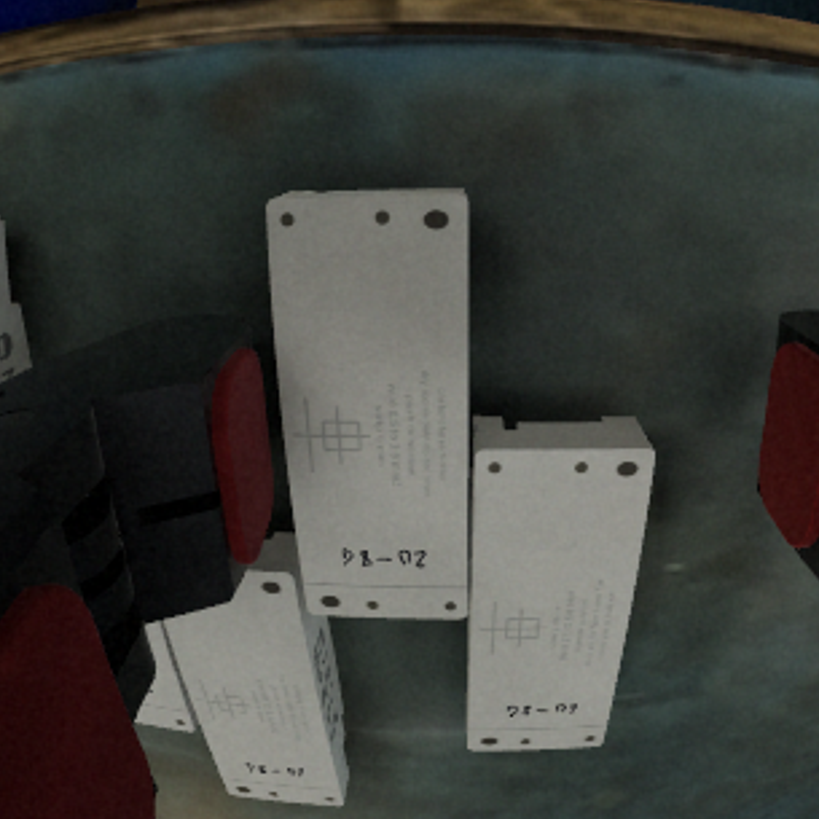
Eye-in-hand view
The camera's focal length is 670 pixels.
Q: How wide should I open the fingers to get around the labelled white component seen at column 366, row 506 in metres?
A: 0.036 metres
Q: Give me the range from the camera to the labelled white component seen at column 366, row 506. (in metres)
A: 0.132 metres
